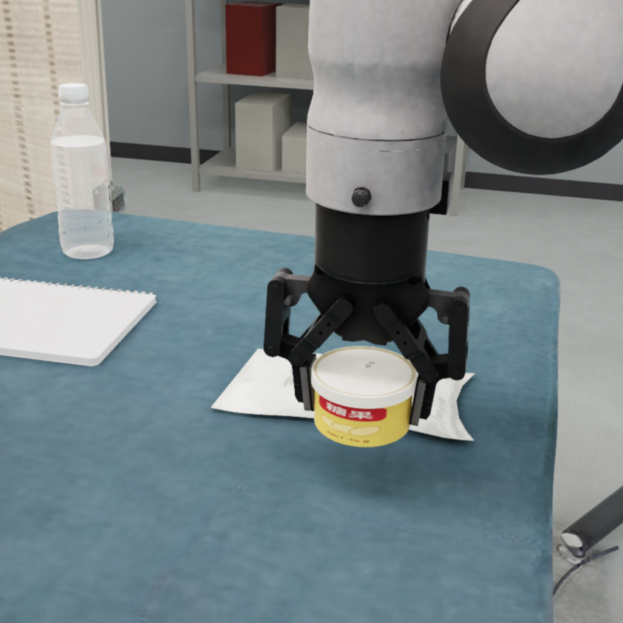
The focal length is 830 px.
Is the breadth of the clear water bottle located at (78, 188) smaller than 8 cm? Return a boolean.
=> true
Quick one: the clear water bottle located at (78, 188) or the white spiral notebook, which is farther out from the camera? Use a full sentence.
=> Of the white spiral notebook and the clear water bottle located at (78, 188), the more remote from the camera is the clear water bottle.
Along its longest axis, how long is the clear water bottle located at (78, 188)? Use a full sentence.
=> Along its longest axis, the clear water bottle located at (78, 188) measures 18.4 cm.
